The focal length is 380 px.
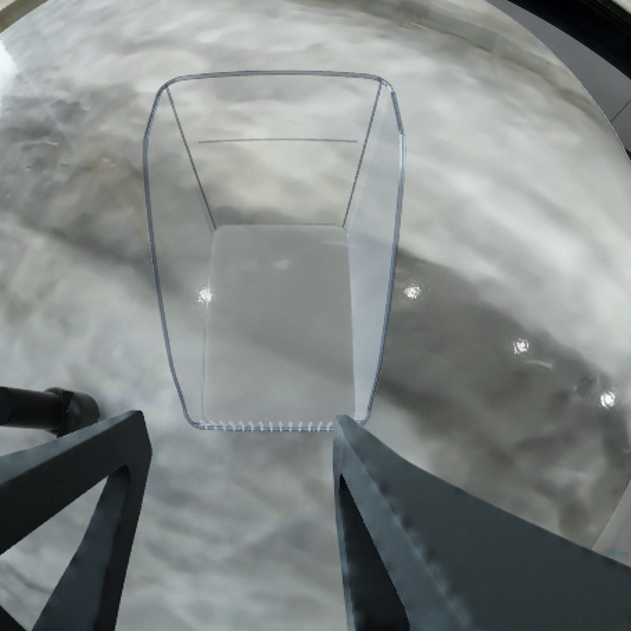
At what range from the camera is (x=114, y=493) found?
7.1cm

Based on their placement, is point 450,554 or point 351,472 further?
point 351,472

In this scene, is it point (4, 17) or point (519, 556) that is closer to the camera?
point (519, 556)

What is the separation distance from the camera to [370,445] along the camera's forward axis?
63 mm

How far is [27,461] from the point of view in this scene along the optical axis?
4.4 centimetres

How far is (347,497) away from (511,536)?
4.9 centimetres

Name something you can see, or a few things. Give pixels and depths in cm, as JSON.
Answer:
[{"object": "clear plastic container", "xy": [233, 200], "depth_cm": 21.2}]

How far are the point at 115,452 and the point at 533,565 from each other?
75 mm

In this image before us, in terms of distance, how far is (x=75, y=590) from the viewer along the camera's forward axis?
5.3cm

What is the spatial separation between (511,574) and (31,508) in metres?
0.061

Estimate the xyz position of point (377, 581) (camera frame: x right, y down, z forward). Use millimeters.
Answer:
(13, 51, 61)

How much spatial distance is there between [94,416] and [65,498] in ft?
0.556

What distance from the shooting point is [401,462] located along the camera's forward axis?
55 millimetres

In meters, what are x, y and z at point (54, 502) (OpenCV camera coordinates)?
(-0.041, 0.030, 0.046)

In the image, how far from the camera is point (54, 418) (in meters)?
0.159

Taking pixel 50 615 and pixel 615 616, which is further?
pixel 50 615

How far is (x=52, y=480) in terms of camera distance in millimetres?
47

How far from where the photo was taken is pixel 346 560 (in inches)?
2.61
